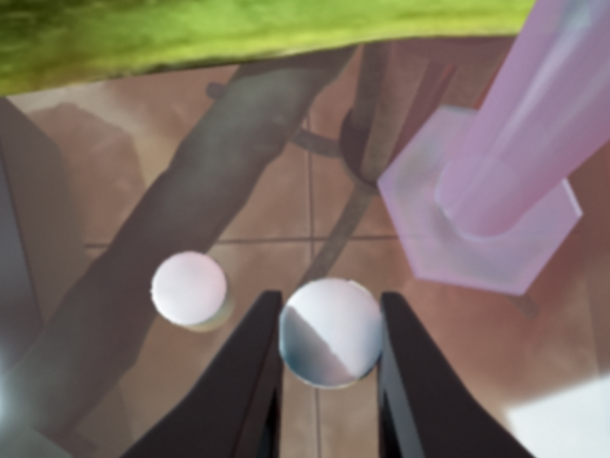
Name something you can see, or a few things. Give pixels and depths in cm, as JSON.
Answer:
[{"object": "bottle cap", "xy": [343, 346], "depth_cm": 10.5}, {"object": "pink plastic measuring cylinder", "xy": [473, 202], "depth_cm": 15.2}]

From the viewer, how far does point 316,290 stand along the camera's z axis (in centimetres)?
10.7

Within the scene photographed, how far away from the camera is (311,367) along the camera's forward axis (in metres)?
0.105

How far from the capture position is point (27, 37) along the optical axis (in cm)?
18.9

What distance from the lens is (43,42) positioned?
18.9 cm

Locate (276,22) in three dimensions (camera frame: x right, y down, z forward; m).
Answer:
(-0.007, -0.056, 0.191)

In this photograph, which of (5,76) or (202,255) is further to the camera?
(5,76)

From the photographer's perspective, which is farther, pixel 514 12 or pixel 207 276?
pixel 514 12

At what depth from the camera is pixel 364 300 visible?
106mm

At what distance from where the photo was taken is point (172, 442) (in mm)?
70

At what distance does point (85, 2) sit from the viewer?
0.628ft

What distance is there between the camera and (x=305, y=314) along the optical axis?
107 millimetres

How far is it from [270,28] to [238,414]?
137mm

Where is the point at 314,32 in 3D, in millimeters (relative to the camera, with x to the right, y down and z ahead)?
(3, -53, 190)

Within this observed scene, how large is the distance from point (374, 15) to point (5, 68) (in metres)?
0.098

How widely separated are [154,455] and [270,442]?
0.035m

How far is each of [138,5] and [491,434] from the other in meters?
0.159

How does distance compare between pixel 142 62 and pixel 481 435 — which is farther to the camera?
pixel 142 62
